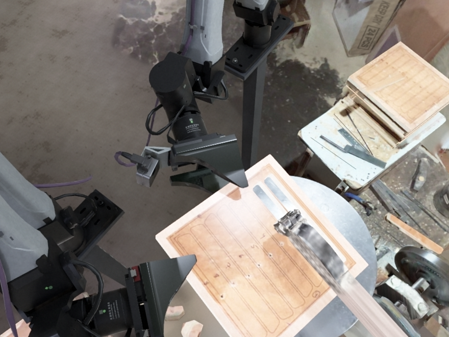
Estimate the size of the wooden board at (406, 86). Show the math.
Real size ≈ 23.7 cm
Edge pixels: (375, 58), (435, 111)
Apparent size = √((435 - 375)² + (111 - 58)²) = 80 px
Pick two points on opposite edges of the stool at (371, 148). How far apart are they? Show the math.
Real size ≈ 22.4 cm
Edge pixels: (344, 114), (387, 168)
Apparent size = √((387 - 344)² + (168 - 114)²) = 69 px
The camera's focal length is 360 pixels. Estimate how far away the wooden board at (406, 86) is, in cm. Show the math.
Distance from the camera = focal length · real size / apparent size = 360 · 23.7 / 80 = 106.7 cm
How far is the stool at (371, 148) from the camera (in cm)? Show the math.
Distance from the camera = focal length · real size / apparent size = 360 · 22.4 / 69 = 116.9 cm
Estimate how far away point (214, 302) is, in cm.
50.4
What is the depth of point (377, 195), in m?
1.119
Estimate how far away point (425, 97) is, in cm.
103.7
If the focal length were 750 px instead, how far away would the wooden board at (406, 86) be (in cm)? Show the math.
Distance from the camera = focal length · real size / apparent size = 750 · 23.7 / 80 = 222.2 cm
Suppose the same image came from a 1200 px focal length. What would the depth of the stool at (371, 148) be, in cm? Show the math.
Distance from the camera = focal length · real size / apparent size = 1200 · 22.4 / 69 = 389.6 cm
